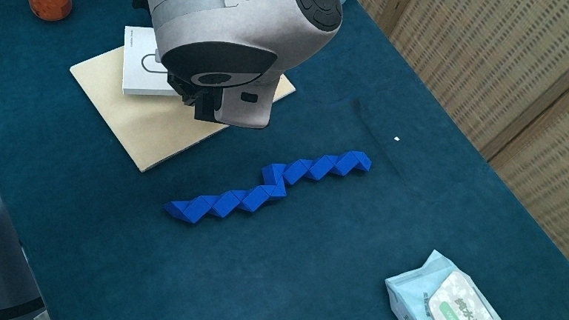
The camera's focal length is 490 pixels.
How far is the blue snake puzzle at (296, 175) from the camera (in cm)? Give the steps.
Real size ≈ 29.6 cm
Edge pixels: (176, 217), (362, 152)
Size in pixels = sqrt((362 - 176)^2 + (217 - 152)^2) = 197 px
Depth = focal length * real size / size in pixels = 490 * 29.6 / 197 = 73.6 cm
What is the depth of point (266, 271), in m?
0.686
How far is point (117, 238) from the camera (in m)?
0.668
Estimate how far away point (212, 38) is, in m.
0.435
